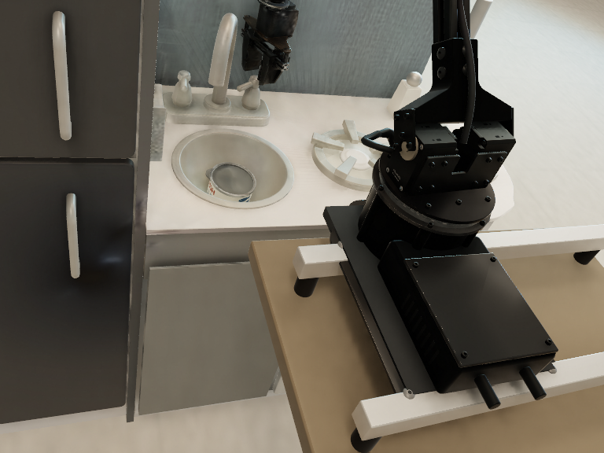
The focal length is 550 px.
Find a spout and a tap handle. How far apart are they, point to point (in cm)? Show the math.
Spout: pixel (226, 58), depth ≈ 64.6 cm
Tap handle: pixel (248, 101), depth ≈ 78.8 cm
Difference across the image ≈ 2.2 cm
Depth difference = 78.8 - 64.6 = 14.2 cm
Total distance = √(difference across the image² + depth difference²) = √(2.2² + 14.2²) = 14.4 cm
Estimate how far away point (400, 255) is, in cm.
42.5
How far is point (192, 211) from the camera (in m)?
0.645
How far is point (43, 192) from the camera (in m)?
0.548
